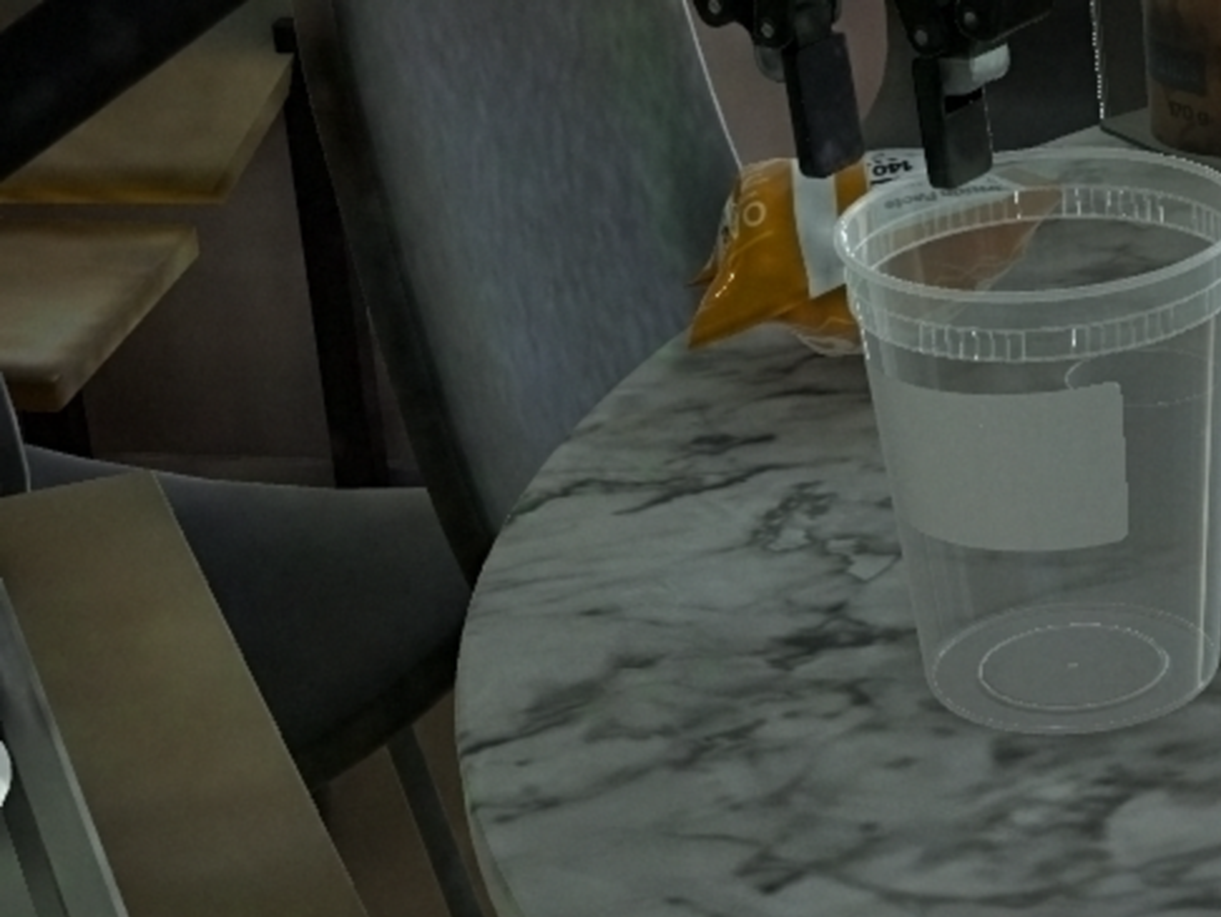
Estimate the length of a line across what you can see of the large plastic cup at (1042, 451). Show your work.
Actual size ≈ 16.8 cm
Edges: (1042, 148), (1042, 732)
Size in the image = 732 - 148 = 584 px
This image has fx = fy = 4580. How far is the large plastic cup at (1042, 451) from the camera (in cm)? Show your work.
Distance = focal length × actual size / size in the image = 4580 × 16.8 / 584 = 131.8 cm
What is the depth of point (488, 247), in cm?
201.8
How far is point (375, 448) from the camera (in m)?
3.11
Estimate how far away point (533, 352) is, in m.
2.05
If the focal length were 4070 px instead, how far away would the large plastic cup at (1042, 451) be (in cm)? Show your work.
Distance = focal length × actual size / size in the image = 4070 × 16.8 / 584 = 117.1 cm
